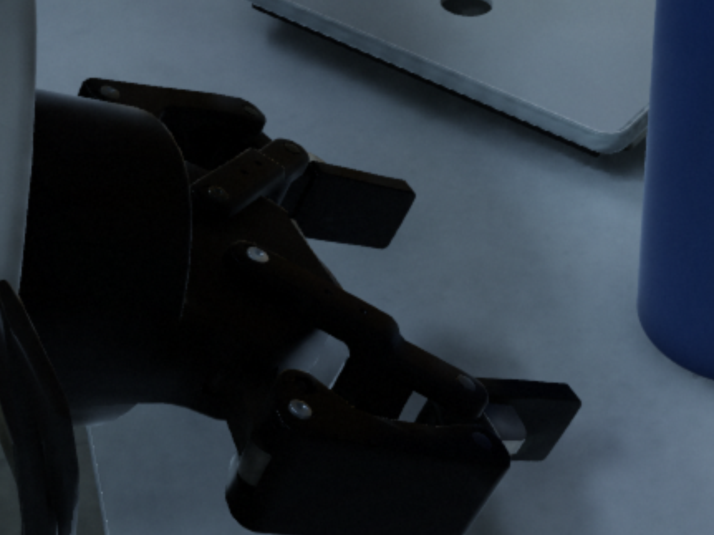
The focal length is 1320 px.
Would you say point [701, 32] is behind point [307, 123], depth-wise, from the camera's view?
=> no
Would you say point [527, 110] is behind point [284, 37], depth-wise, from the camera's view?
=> no
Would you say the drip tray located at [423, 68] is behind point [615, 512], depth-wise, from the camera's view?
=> yes
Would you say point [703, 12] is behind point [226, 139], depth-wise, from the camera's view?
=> no
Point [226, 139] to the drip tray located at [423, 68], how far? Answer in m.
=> 0.126
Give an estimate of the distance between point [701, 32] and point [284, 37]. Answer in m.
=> 0.244
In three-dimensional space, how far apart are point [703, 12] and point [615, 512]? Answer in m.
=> 0.133
